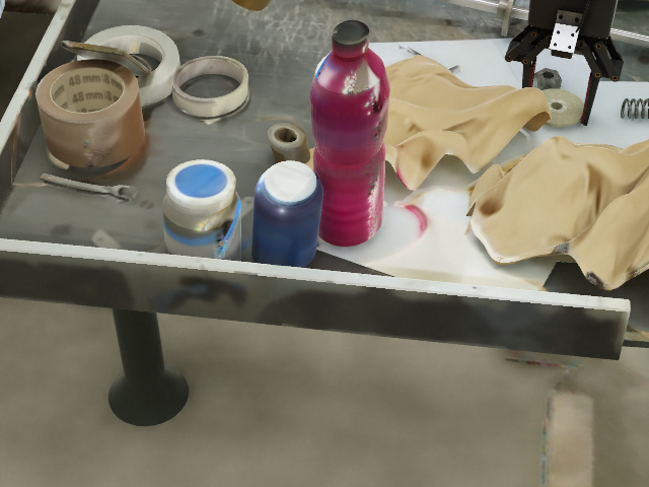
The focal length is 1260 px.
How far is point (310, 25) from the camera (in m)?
1.66
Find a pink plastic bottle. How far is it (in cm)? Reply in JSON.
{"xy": [357, 81], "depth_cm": 121.2}
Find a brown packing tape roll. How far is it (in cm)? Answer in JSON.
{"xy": [92, 97], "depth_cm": 149.3}
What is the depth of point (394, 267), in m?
1.34
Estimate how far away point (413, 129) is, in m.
1.46
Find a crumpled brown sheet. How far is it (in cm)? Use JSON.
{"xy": [413, 142], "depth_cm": 139.5}
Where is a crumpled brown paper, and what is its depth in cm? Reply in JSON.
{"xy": [585, 212], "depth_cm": 132.4}
